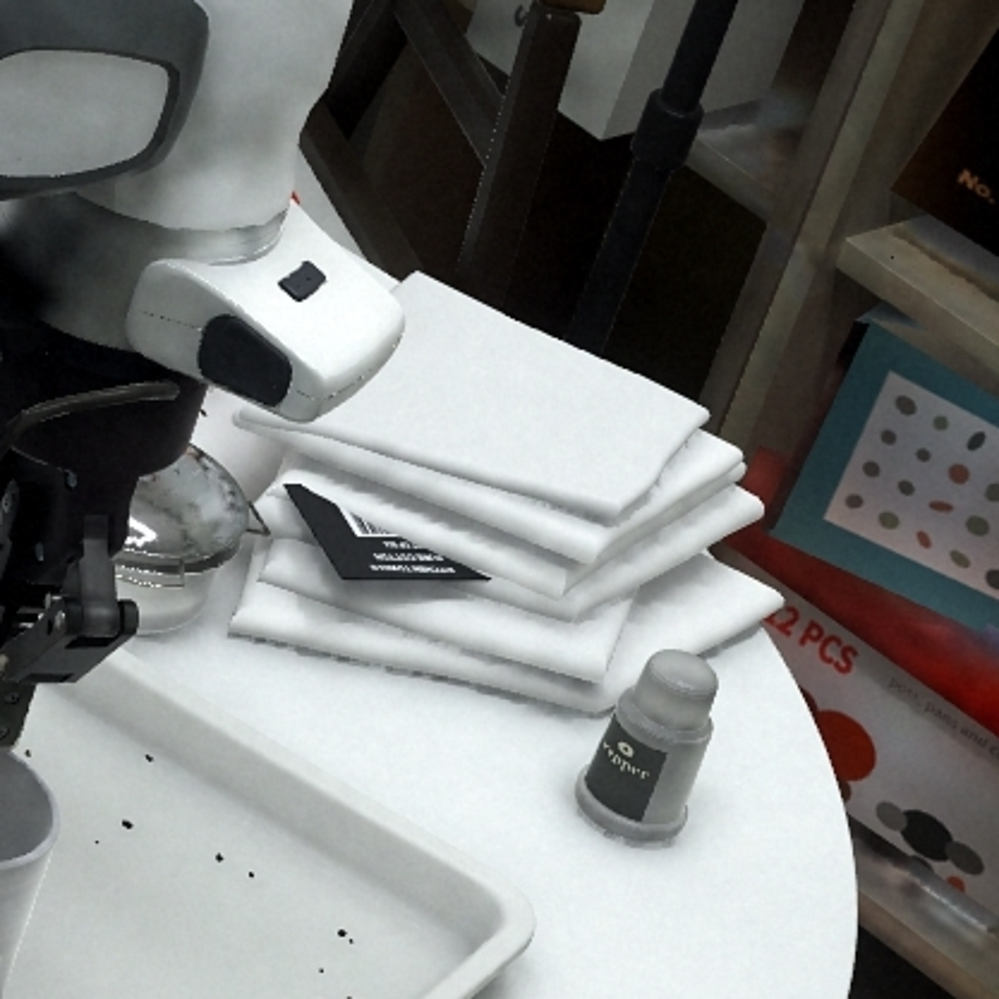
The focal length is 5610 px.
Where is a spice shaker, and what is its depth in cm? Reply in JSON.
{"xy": [655, 775], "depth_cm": 214.2}
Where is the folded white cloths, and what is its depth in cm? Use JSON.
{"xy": [492, 420], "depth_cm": 224.4}
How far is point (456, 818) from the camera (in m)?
2.13
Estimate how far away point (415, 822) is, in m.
2.12
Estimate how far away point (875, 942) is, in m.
3.50
